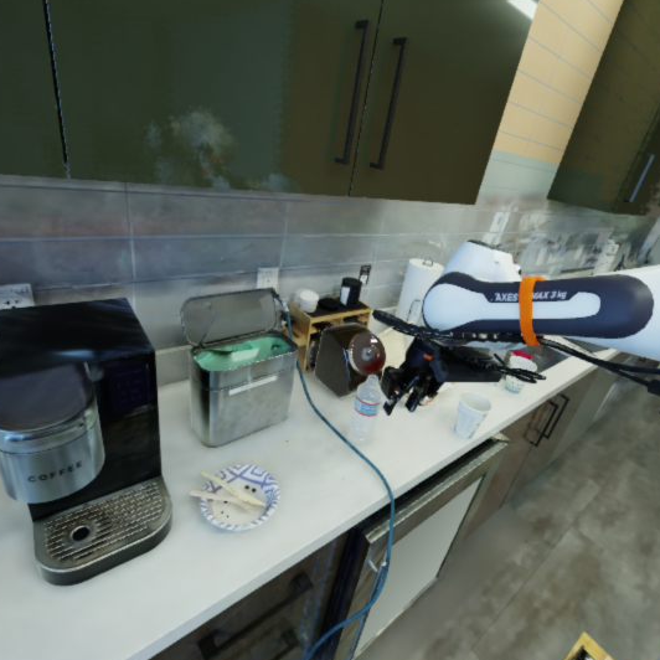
> Which one is closer to the lens, the drip tray at (117,541) or the blue patterned paper bowl at (254,478), in this image?
The drip tray.
> I'd like to know which is nearer the camera: the clear plastic water bottle at (364,406) or the surface at (273,517).
The surface at (273,517).
> Say the depth of the dark container at (335,349).
1097 millimetres.
> Between the surface at (333,258) and the steel bin at (227,339), which is further from where the shot was taken?
The surface at (333,258).
> What is the depth value of the coffee machine at (39,407)?
480 millimetres.
> Need the closer of the surface at (151,367) and the surface at (442,630) to the camera.
The surface at (151,367).
> how far between the coffee machine at (39,407) and the dark container at (335,349)
724 millimetres.
